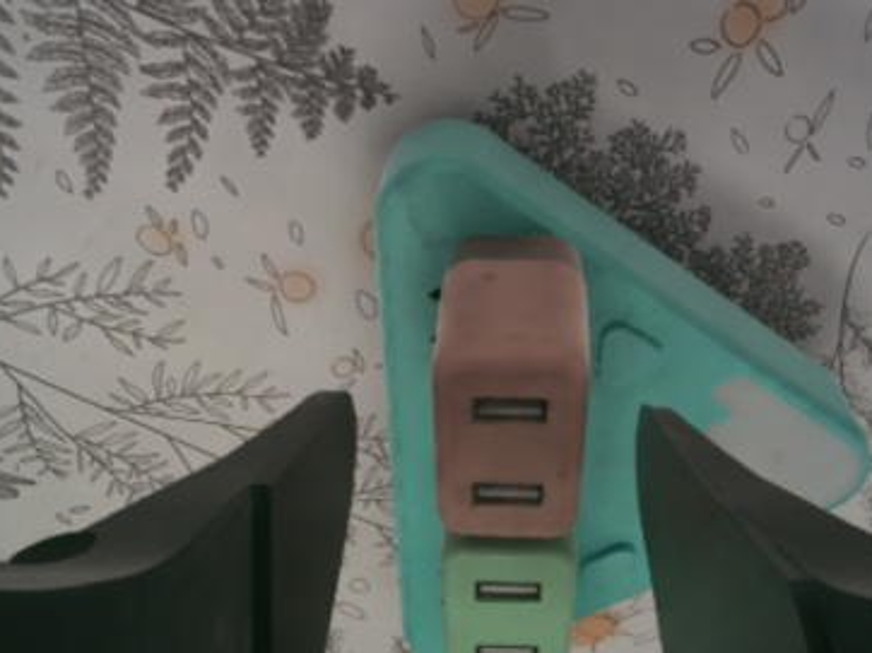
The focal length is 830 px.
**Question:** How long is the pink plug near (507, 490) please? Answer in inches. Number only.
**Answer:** 2.3

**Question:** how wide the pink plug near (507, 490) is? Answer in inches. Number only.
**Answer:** 1.0

